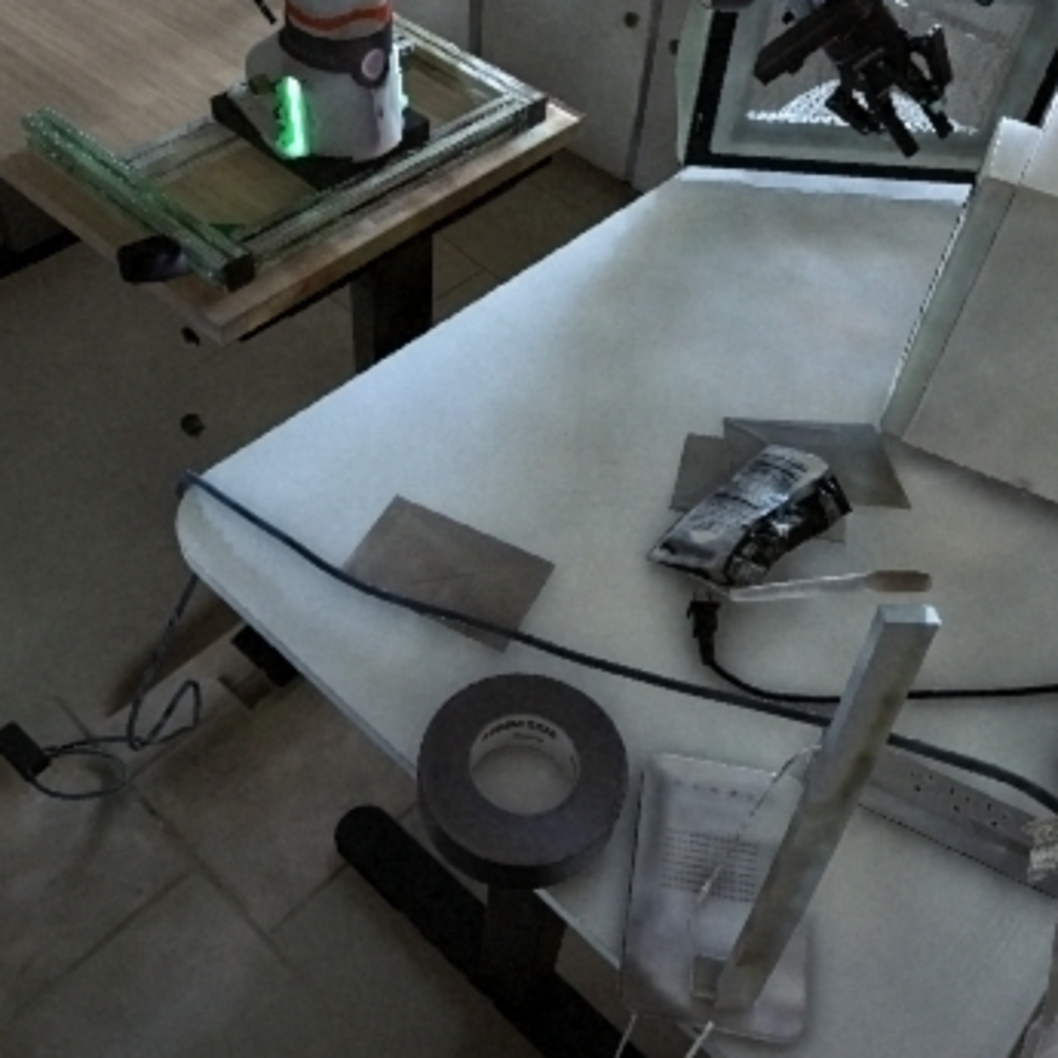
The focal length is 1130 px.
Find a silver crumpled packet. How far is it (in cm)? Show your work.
Position in the image: (719, 550)
Endpoints: (690, 573), (829, 463)
Span in pixels = sqrt((829 - 690)^2 + (573 - 463)^2) = 177 px
Real span: about 16.4 cm
Distance = focal length * real span / span in pixels = 1130 * 16.4 / 177 = 104.7 cm
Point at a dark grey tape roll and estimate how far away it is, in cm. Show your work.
Position in the image: (446, 795)
Endpoints: (522, 674), (522, 888)
Span in pixels = 888 - 674 = 214 px
Real span: about 15.9 cm
Distance = focal length * real span / span in pixels = 1130 * 15.9 / 214 = 84.0 cm
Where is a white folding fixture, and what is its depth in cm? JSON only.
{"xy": [743, 995], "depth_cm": 74.8}
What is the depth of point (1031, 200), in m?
0.901
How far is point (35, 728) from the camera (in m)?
1.684
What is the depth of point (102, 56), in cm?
151.0
